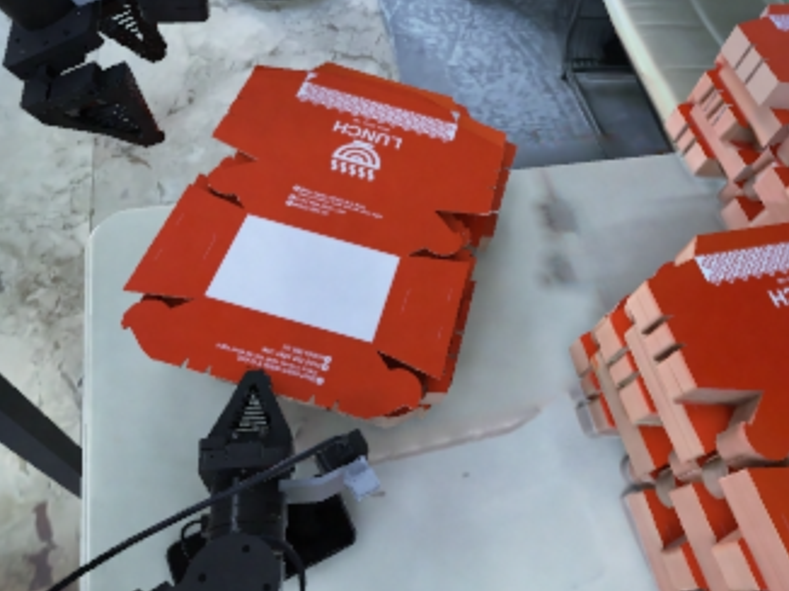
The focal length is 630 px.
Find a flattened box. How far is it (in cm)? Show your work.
Position in the image: (301, 308)
Edge pixels: (179, 199), (464, 281)
Span in pixels = √((464 − 179)² + (281 − 199)²) = 297 px
Physical span ≈ 30.2 cm
Distance from the camera = focal length × physical span / span in pixels = 630 × 30.2 / 297 = 64.1 cm
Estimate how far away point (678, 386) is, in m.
0.562
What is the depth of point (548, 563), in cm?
64.0
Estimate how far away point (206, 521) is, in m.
0.475
